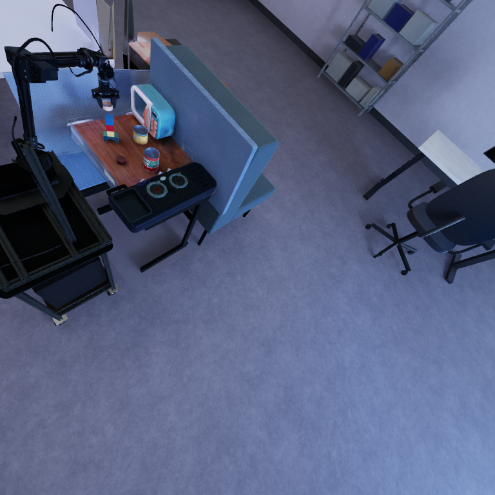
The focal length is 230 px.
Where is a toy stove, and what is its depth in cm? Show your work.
Position in the image: (136, 200)
Edge pixels: (154, 176), (173, 213)
Apparent size = √((173 - 154)² + (213 - 176)²) = 42 px
True size ≈ 18.5 cm
Distance = focal length × true size / apparent size = 230 × 18.5 / 42 = 101.3 cm
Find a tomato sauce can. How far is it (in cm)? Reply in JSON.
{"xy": [148, 165], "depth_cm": 100.3}
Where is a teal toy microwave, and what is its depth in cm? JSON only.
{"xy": [164, 116], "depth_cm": 103.1}
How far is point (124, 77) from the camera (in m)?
1.144
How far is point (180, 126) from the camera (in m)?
1.094
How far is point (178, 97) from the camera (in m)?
1.013
